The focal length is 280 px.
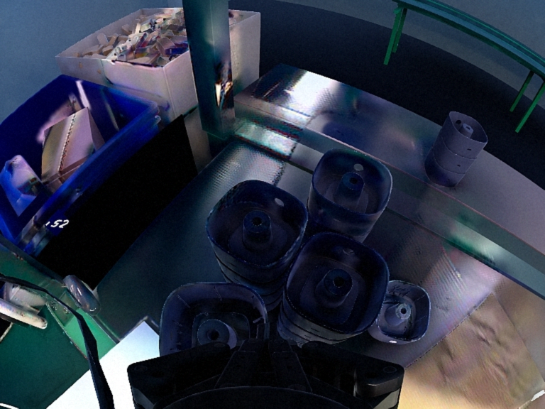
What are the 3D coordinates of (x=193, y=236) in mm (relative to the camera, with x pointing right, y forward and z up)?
(-125, 420, -51)

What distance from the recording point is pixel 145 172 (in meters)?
0.490

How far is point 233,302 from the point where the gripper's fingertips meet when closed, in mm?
59

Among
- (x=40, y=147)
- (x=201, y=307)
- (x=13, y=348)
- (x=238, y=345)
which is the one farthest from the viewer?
(x=40, y=147)

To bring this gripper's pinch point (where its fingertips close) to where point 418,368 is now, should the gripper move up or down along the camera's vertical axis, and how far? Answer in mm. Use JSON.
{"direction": "down", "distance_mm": 136}

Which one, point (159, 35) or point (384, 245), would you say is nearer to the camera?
point (384, 245)

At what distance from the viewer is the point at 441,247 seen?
41.5 cm

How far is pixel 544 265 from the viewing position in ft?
1.234

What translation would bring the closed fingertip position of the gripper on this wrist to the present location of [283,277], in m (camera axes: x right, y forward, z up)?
(0.015, 0.085, 0.021)

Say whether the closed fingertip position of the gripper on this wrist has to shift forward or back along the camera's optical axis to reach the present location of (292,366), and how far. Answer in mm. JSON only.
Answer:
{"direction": "back", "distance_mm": 81}

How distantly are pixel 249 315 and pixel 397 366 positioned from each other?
15.0cm

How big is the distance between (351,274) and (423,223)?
0.260 metres

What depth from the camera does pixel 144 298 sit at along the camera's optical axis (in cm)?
35.8

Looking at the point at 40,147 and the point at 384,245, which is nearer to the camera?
the point at 384,245

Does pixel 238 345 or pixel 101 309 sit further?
pixel 101 309

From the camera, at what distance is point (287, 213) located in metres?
0.279

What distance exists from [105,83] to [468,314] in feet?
3.241

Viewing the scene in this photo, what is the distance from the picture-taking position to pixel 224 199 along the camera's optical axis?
0.838 ft

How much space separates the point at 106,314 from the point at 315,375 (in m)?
0.352

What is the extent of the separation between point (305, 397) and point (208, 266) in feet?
1.167

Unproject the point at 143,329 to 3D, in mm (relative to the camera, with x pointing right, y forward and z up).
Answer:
(-177, 323, -172)

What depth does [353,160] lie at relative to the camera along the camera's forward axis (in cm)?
30.2

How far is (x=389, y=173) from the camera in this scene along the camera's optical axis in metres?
0.276

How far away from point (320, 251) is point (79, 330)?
1.205 ft

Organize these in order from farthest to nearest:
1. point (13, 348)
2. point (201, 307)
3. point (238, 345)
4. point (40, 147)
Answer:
point (40, 147) → point (13, 348) → point (201, 307) → point (238, 345)

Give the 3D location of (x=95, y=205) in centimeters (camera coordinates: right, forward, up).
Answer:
(-30.5, 40.7, -0.2)

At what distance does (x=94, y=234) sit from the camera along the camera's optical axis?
429 mm
